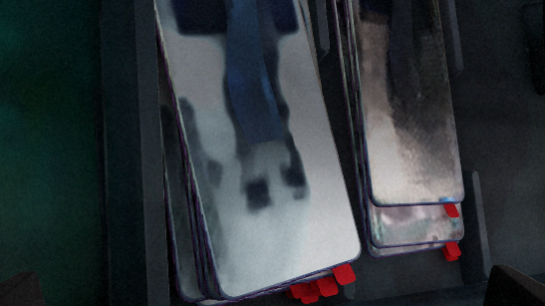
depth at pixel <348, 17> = 32.7 cm
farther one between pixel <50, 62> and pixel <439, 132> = pixel <439, 132>
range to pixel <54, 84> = 27.7 cm
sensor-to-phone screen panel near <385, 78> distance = 32.8 cm
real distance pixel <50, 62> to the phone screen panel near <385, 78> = 17.8 cm
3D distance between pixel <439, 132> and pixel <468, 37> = 8.9 cm
